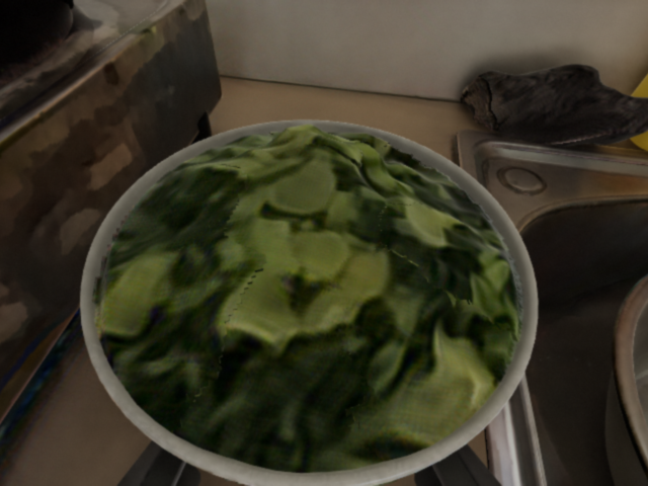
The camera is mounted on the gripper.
1. Is pixel x=338, y=186 less than 220mm out from the lens?
yes
2. In the actual world, pixel x=450, y=280 is how far from pixel x=309, y=458? Tell me briefly.
A string stretched from pixel x=450, y=280 to pixel x=309, y=458 would measure 61mm.
3. checking depth order, pixel x=8, y=447 or the chopped greens seen at x=274, y=210 nearer the camera? Answer in a sentence.
Weighing pixel x=8, y=447 against the chopped greens seen at x=274, y=210 for camera distance, the nearer is the chopped greens seen at x=274, y=210.
